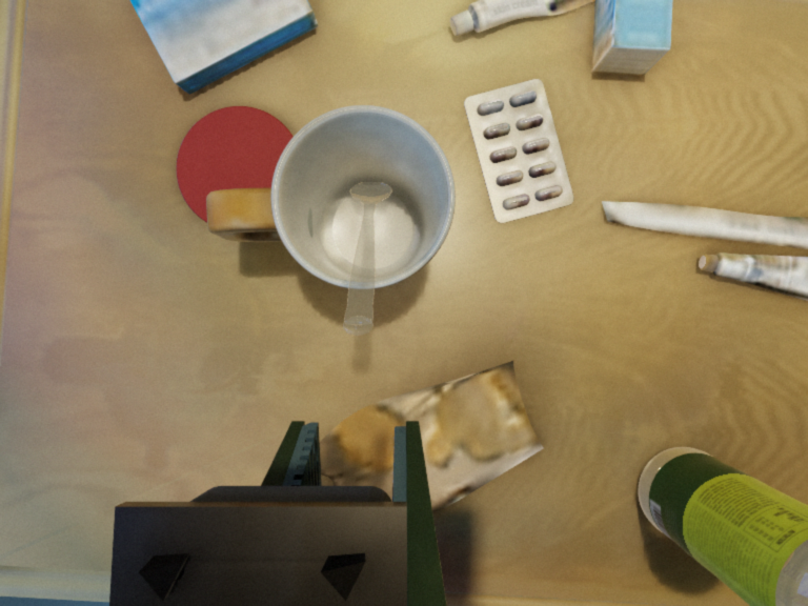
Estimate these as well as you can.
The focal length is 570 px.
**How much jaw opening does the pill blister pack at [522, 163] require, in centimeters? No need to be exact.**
6

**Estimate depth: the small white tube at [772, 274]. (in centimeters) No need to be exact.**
39

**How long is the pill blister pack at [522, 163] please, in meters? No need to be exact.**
0.09

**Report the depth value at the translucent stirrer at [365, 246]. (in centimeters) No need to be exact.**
30

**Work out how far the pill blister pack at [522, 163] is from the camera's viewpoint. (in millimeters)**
402

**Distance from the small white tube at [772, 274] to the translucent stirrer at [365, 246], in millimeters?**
293

